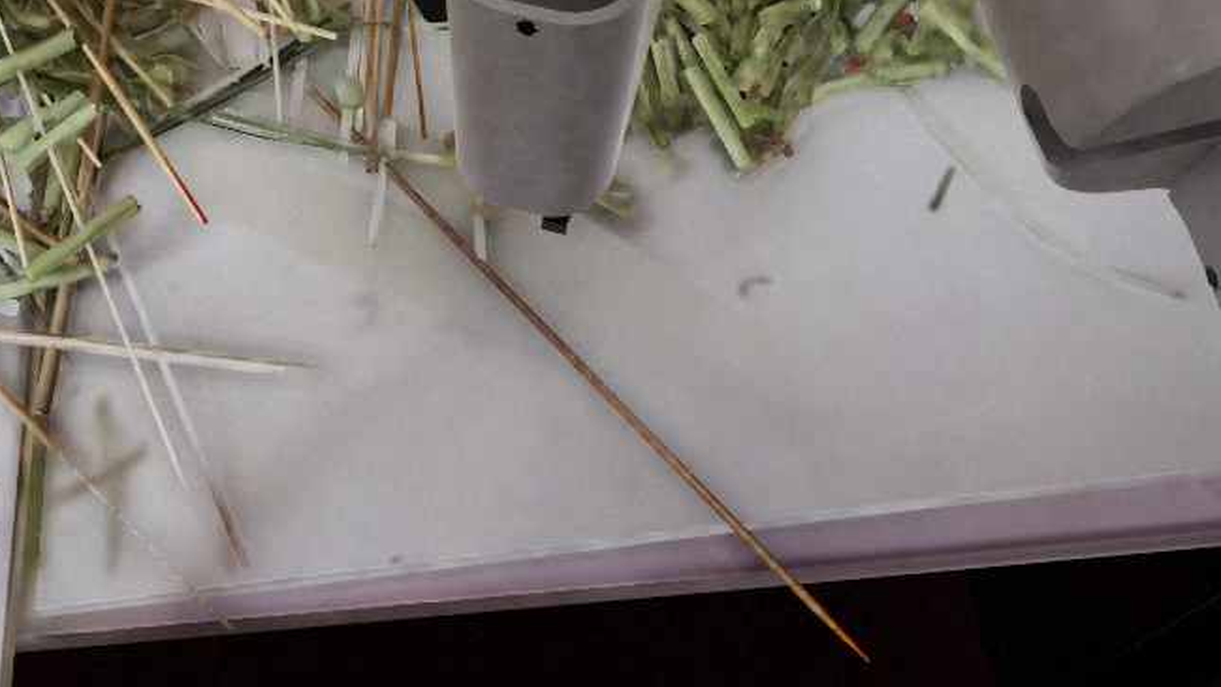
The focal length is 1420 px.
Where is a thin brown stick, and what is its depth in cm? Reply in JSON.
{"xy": [437, 221], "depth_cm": 52.6}
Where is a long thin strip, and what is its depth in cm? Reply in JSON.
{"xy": [237, 550], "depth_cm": 46.1}
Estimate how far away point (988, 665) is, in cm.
118.3
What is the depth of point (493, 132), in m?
0.360
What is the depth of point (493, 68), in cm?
33.6
